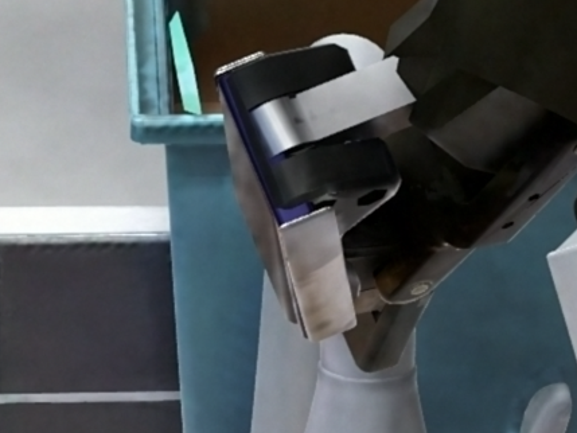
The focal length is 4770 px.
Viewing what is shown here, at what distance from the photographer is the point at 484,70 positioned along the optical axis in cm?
78.1

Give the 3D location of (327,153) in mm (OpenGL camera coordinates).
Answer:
(6, 10, -794)

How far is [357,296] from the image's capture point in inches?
33.12

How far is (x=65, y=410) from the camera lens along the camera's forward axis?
1.11 meters

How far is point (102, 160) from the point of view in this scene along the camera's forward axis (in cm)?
222.9

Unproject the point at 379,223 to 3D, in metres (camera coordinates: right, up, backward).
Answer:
(0.016, -0.001, -0.847)

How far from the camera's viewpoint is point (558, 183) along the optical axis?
82.0cm

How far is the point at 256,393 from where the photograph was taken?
1.02 metres

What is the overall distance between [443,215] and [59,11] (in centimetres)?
150.1

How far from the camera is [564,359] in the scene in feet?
3.50

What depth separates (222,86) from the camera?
0.80 meters

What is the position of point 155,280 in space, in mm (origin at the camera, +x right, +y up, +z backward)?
(-30, -15, -1091)

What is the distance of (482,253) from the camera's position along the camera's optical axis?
3.415 ft
